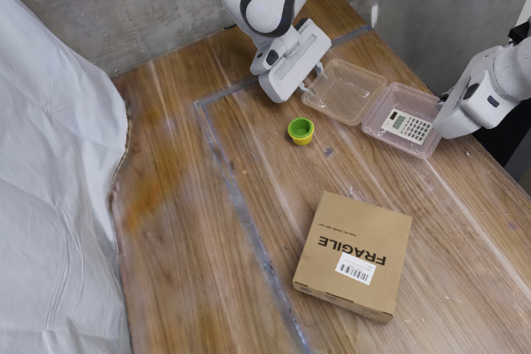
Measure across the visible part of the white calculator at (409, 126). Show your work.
Physical size: about 8.5 cm
Edge pixels: (387, 117), (427, 134)
Apparent size = sqrt((427 - 387)^2 + (134 - 117)^2) = 43 px
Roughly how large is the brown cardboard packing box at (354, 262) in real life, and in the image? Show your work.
Physical size: about 16.5 cm
Edge pixels: (340, 306), (374, 204)
Apparent size = sqrt((374 - 340)^2 + (306 - 204)^2) = 108 px
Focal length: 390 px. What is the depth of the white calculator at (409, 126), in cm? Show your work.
Depth = focal length * physical size / apparent size = 390 * 8.5 / 43 = 77.1 cm
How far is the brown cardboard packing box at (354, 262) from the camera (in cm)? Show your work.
Depth = focal length * physical size / apparent size = 390 * 16.5 / 108 = 59.6 cm
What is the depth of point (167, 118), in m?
0.944
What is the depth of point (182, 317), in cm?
67.6
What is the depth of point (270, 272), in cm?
69.1
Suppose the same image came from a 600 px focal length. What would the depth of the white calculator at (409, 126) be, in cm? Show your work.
Depth = focal length * physical size / apparent size = 600 * 8.5 / 43 = 118.6 cm
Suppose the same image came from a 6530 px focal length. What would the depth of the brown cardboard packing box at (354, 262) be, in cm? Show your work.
Depth = focal length * physical size / apparent size = 6530 * 16.5 / 108 = 997.6 cm
